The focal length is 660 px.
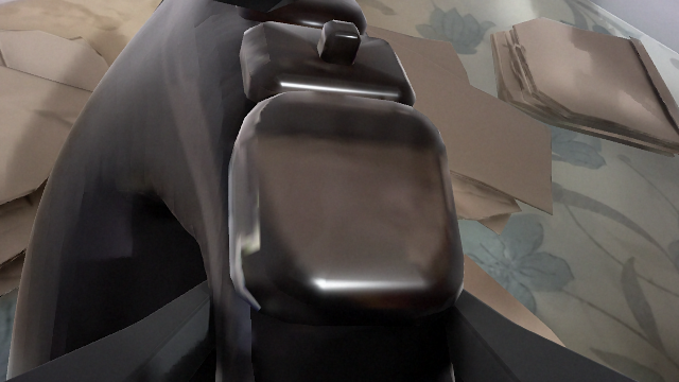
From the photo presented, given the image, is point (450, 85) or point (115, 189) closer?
point (115, 189)

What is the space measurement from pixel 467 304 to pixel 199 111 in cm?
6.2

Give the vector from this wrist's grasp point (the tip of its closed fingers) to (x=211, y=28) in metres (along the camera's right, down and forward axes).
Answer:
(-0.026, -0.057, 0.013)

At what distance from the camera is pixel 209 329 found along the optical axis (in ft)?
0.358

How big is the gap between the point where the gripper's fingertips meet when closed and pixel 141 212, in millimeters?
58

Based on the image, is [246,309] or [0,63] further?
[0,63]

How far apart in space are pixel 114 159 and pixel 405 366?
0.095 meters

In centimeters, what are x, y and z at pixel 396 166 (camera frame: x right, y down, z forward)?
(0.9, -0.4, 10.5)

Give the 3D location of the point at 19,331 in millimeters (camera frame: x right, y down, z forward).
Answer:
(-84, 37, 172)

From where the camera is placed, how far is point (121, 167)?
0.156 meters

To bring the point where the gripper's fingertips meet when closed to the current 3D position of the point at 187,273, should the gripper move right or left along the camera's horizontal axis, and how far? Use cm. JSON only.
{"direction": "left", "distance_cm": 3.6}

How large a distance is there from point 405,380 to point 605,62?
59.4 cm

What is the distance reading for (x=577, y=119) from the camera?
0.542 meters

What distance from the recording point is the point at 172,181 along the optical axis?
0.441 feet

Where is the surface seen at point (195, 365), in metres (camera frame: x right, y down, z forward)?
(-0.022, 0.027, 0.101)

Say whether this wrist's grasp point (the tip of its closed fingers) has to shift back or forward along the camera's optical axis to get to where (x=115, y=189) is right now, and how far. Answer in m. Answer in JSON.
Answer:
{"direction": "forward", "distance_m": 0.029}

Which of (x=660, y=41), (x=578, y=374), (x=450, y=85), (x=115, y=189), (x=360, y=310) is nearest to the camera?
(x=578, y=374)

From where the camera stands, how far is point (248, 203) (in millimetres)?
99

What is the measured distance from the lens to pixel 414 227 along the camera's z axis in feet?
0.331

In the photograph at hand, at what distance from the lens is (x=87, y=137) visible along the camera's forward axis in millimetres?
175

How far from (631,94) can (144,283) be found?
0.538m

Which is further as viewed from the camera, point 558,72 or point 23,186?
point 558,72

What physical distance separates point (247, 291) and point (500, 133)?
0.433 metres

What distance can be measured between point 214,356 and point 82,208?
67 mm

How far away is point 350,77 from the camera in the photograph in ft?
0.387

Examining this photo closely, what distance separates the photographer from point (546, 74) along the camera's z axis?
1.866 feet

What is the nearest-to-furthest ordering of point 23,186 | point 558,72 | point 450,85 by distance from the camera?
point 23,186 < point 450,85 < point 558,72
